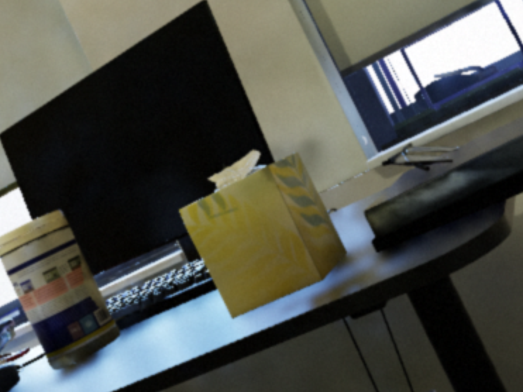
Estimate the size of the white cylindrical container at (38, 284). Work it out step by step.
Physical size: about 20.6 cm
Edges: (25, 223), (88, 355)
Size in the image = sqrt((88 - 25)^2 + (355 - 223)^2) = 146 px
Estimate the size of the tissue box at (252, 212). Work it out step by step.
Physical size: about 14.6 cm
Edges: (230, 166), (292, 293)
Size in the image = sqrt((292 - 230)^2 + (293 - 166)^2) = 141 px
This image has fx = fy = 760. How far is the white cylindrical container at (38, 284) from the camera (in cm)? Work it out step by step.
Distance = focal length * physical size / size in the image = 760 * 20.6 / 146 = 107.2 cm
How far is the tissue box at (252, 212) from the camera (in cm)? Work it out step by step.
Distance = focal length * physical size / size in the image = 760 * 14.6 / 141 = 78.7 cm
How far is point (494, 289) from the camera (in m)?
1.51
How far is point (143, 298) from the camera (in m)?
1.20
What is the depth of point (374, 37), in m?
1.58
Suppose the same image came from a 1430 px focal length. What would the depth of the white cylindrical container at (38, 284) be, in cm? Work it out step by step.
Distance = focal length * physical size / size in the image = 1430 * 20.6 / 146 = 201.8 cm
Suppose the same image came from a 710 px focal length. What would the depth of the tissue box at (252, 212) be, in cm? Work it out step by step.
Distance = focal length * physical size / size in the image = 710 * 14.6 / 141 = 73.5 cm
